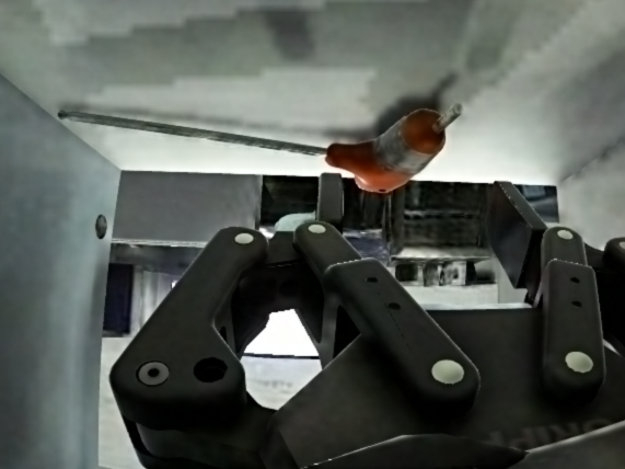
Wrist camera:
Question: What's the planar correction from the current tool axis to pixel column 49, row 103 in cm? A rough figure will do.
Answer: Left by 16 centimetres and up by 3 centimetres

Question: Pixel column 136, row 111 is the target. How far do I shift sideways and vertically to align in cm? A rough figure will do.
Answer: Left by 12 centimetres and up by 2 centimetres

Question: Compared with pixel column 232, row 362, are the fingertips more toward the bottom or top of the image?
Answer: Top

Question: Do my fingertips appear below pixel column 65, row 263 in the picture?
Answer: No

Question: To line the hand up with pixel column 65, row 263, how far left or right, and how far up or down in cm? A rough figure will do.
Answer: Left by 17 centimetres and down by 6 centimetres

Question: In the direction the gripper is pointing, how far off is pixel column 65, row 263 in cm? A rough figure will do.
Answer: Approx. 3 centimetres

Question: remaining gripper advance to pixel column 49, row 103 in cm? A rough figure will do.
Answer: Approx. 4 centimetres

